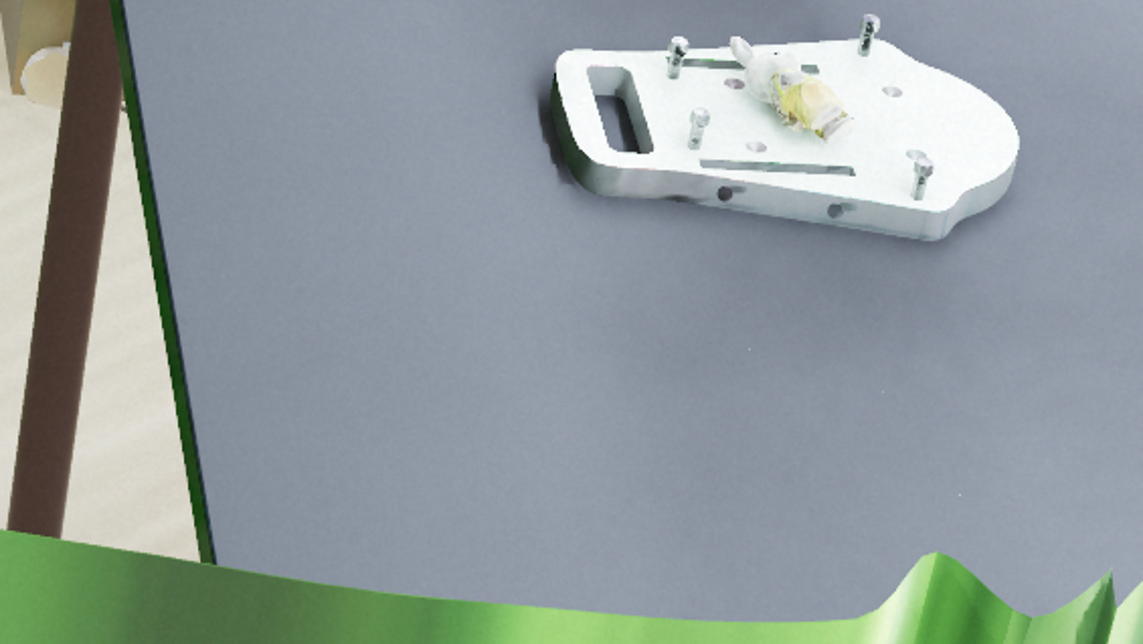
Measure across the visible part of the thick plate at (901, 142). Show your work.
True size: about 28.5 cm
Edge pixels: (552, 79), (1019, 144)
Size in the image = sqrt((1019 - 552)^2 + (144 - 79)^2) = 472 px
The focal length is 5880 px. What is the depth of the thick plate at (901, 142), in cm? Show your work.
Depth = focal length * true size / size in the image = 5880 * 28.5 / 472 = 355.0 cm
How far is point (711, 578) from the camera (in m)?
3.17
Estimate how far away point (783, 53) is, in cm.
353.3
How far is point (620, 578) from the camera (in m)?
3.16
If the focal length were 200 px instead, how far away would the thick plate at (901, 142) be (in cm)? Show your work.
Depth = focal length * true size / size in the image = 200 * 28.5 / 472 = 12.1 cm
